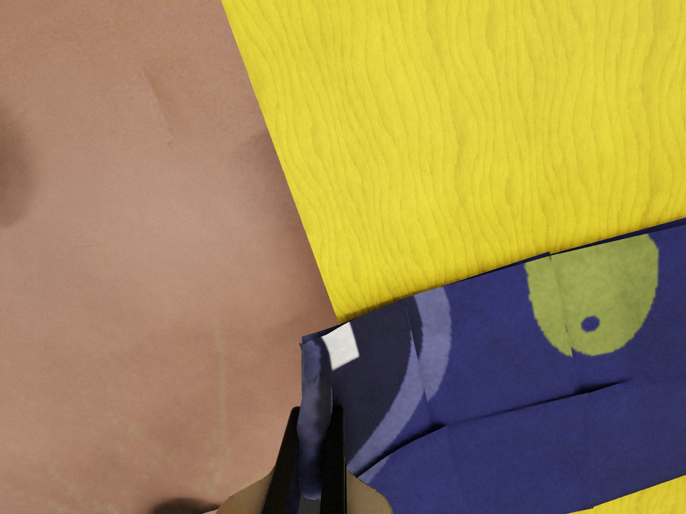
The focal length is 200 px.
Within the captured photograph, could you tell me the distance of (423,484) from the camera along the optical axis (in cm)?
10.6

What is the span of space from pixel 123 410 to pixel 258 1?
0.385 metres

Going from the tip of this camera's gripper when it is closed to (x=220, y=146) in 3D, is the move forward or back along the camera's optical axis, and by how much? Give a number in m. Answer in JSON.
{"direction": "forward", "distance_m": 0.081}

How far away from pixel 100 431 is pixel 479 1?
0.487m

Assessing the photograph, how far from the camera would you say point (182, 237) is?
0.185 meters

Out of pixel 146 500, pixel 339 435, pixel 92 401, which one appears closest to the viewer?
pixel 339 435

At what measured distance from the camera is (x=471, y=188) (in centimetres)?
9.4

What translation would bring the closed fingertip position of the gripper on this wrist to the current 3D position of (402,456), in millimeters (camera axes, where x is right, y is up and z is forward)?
(40, -27, 15)

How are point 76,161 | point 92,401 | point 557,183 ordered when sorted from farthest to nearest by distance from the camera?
point 92,401
point 76,161
point 557,183

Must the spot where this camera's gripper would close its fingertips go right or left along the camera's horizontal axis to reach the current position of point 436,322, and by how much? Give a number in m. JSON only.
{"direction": "right", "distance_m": 0.056}

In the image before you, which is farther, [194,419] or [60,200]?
[194,419]

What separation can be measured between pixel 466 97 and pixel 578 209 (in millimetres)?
75

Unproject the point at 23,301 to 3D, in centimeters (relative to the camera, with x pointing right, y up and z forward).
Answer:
(-32.3, -4.5, 20.4)

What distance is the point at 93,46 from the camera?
154 mm

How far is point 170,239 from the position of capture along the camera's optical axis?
185 mm

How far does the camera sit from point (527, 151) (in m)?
0.090

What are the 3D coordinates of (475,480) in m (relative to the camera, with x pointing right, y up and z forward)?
(0.072, -0.121, 0.109)

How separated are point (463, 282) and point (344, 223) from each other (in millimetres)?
64

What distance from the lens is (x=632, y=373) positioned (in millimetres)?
101

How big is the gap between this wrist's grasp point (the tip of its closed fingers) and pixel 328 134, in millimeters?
128

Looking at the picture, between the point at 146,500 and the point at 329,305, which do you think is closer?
the point at 329,305

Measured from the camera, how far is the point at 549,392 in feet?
0.333

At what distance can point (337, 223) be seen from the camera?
10.0 cm

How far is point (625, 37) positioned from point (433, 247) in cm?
10.9

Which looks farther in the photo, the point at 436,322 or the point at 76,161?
the point at 76,161

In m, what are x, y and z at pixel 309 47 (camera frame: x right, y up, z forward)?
(-0.014, 0.088, 0.084)

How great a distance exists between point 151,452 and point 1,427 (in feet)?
0.596
